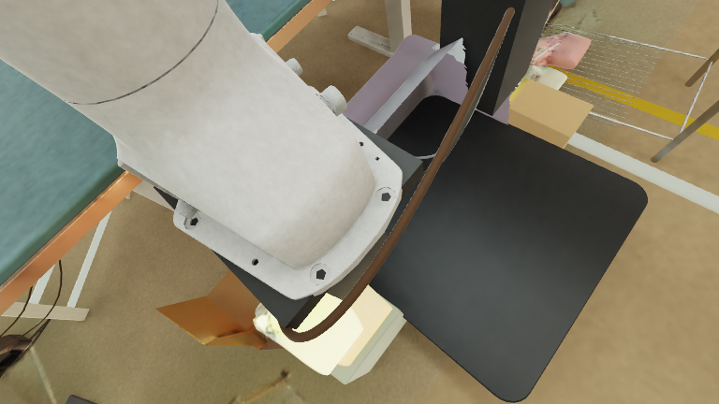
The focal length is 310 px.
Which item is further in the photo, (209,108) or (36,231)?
(36,231)

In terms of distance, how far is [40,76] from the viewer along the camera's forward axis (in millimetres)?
144

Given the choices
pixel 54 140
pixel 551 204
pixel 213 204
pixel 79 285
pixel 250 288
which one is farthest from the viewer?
pixel 79 285

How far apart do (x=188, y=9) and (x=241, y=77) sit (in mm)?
41

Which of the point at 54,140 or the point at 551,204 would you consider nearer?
the point at 54,140

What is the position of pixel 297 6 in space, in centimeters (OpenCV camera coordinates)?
(-8.6, -27.2, 42.9)

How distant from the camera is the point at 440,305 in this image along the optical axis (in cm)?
74.6

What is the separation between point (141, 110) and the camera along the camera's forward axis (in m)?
0.17

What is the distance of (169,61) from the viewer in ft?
0.51

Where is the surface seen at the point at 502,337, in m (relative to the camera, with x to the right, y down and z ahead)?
(0.320, 0.304, 0.695)

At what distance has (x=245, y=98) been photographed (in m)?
0.19

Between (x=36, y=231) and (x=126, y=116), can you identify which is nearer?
(x=126, y=116)

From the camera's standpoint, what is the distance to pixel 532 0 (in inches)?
18.36

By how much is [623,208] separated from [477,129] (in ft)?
1.34

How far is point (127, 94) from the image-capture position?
157 millimetres

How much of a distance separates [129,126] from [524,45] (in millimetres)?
634

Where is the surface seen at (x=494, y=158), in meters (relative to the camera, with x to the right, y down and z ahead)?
(0.381, -0.123, 0.872)

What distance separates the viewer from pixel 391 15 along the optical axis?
1.16 m

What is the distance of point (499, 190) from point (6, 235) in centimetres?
91.7

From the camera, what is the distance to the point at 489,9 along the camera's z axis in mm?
492

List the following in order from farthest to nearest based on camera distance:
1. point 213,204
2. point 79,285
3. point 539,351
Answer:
point 79,285
point 539,351
point 213,204

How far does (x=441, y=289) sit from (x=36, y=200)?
736mm

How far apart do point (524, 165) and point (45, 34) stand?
924mm
